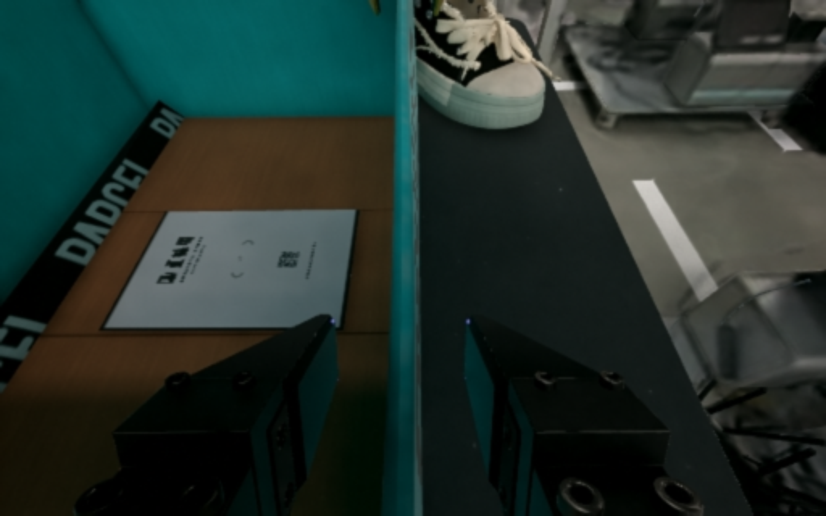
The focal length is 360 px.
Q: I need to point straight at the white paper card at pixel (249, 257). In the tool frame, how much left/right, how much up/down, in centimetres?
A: Move the gripper 12.6 centimetres left and 2.0 centimetres down.
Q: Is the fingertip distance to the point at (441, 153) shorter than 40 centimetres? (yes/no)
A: yes
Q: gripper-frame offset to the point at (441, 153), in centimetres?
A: The hand-frame displacement from the fingertips to the point at (441, 153) is 3.1 centimetres right, 6.0 centimetres up and 28.4 centimetres forward.
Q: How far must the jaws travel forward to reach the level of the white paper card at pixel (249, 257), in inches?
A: 7.1 inches from the fingertips.
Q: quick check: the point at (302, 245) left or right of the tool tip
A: Pretty sure it's left.
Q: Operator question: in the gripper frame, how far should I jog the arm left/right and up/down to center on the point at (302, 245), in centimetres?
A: The in-plane displacement from the gripper axis to the point at (302, 245) amounts to 8.6 centimetres left and 1.3 centimetres down.
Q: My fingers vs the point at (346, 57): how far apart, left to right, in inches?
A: 2.4 inches left or so.
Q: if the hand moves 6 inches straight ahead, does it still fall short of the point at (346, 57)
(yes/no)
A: yes
